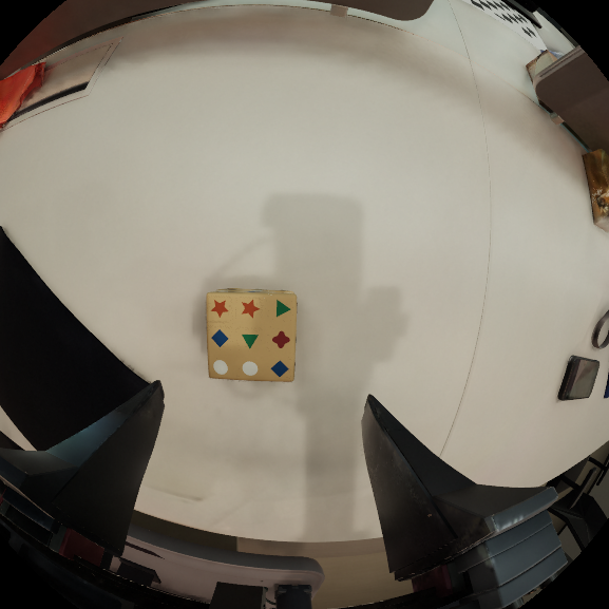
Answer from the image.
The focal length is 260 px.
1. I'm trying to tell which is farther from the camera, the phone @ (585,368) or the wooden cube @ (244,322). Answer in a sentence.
The phone is the more distant one.
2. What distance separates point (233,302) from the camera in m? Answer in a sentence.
I'd estimate 0.156 m.
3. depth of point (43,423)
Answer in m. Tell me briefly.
Around 0.203 m.
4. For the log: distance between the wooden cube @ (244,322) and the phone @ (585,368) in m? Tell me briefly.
Roughly 0.546 m.
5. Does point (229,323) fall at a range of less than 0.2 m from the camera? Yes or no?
Yes.
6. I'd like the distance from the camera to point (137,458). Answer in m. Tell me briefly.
0.073 m from the camera.
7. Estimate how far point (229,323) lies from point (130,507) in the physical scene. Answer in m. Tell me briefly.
About 0.117 m.
